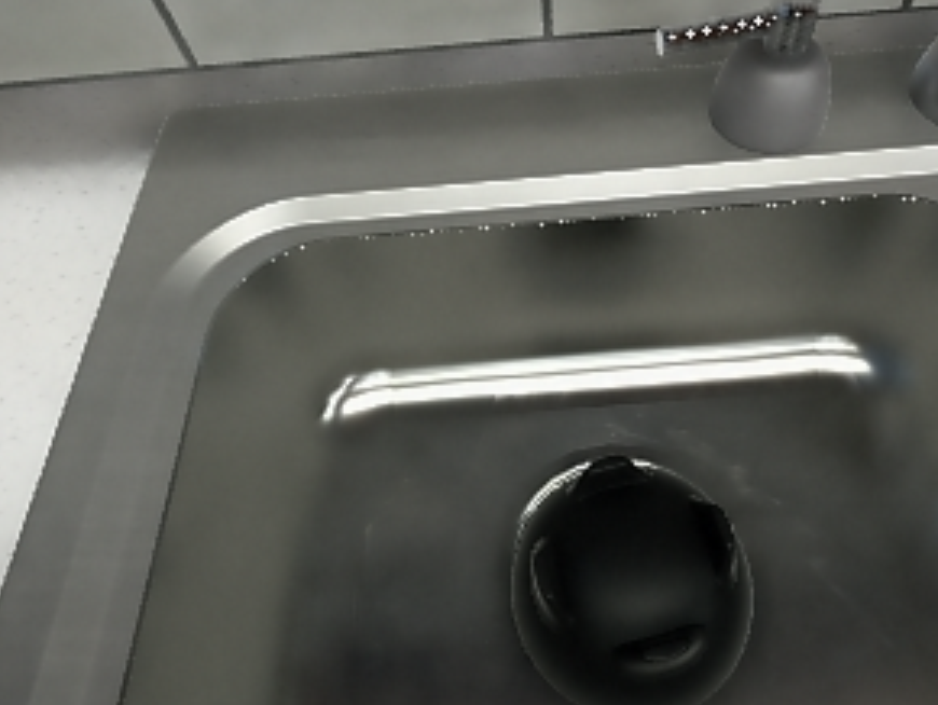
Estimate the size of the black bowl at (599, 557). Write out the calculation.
Real size ≈ 11.3 cm
Edge pixels: (576, 704), (688, 481)
Apparent size = √((688 − 576)² + (704 − 481)²) = 250 px
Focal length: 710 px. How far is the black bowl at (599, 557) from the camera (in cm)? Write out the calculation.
Depth = focal length × real size / apparent size = 710 × 11.3 / 250 = 32.1 cm
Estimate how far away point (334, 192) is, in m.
0.344
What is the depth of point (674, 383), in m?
0.419
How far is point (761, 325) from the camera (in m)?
0.414
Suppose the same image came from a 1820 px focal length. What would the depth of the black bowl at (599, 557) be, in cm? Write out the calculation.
Depth = focal length × real size / apparent size = 1820 × 11.3 / 250 = 82.3 cm
